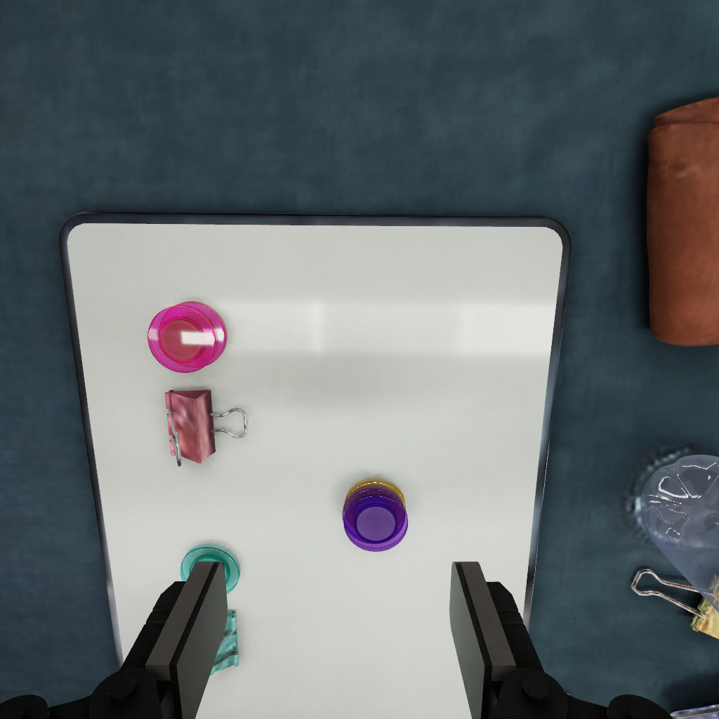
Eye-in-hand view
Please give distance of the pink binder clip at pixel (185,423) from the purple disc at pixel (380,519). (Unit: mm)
102 millimeters
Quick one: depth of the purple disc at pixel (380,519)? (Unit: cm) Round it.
24 centimeters
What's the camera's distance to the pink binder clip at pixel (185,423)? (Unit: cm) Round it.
24 centimeters
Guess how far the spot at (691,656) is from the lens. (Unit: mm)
291 millimeters
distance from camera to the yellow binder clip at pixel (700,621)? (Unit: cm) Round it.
27 centimeters
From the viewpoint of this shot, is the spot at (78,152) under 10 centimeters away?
no
